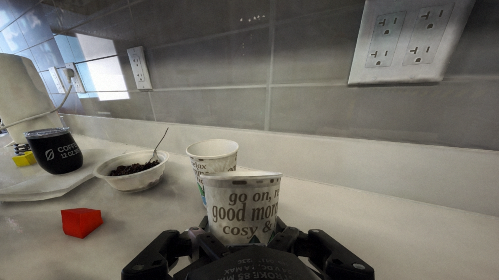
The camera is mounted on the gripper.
Input: Is the gripper going to be short of the red block at pixel (73, 227) even after moving 40 mm in the direction it points?
A) Yes B) No
Output: A
Input: I want to know the distance between the gripper fingertips and the white bowl at pixel (153, 178).
A) 260 mm B) 126 mm C) 1106 mm D) 536 mm
Output: A
Input: Lateral offset direction of the red block at pixel (73, 227) relative to the TCP: left or right?
A) right B) left
Output: B
